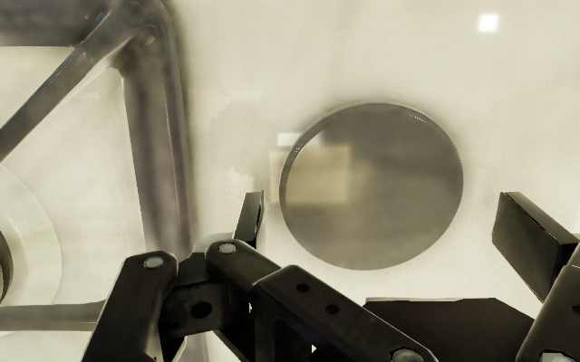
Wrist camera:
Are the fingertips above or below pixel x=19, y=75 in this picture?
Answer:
below
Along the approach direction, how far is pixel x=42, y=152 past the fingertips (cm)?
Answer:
1.8 centimetres
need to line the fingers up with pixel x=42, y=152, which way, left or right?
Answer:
left
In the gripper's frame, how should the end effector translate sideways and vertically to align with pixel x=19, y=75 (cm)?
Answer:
left: 13.7 centimetres, up: 4.6 centimetres
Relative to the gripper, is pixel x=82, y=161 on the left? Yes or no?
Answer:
yes
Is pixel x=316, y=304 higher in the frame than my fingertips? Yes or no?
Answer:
no
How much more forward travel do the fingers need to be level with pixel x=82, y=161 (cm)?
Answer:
1.8 centimetres
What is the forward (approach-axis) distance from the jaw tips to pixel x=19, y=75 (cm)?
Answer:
1.4 centimetres
